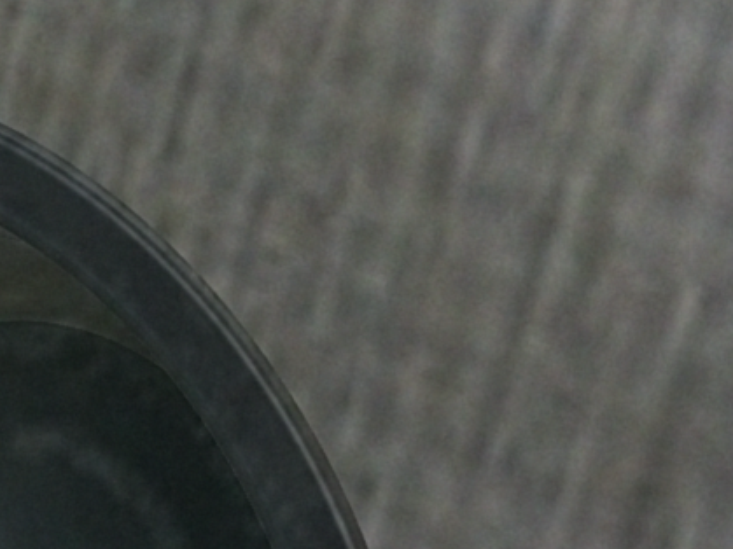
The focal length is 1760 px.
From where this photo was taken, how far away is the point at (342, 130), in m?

That's 0.244 meters.

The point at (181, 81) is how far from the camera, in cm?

About 25.2 centimeters.

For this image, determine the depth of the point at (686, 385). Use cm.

The depth is 23.1 centimeters.

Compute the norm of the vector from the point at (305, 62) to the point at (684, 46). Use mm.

The distance is about 53 millimeters.

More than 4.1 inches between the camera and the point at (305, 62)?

yes

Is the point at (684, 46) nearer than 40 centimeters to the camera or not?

yes

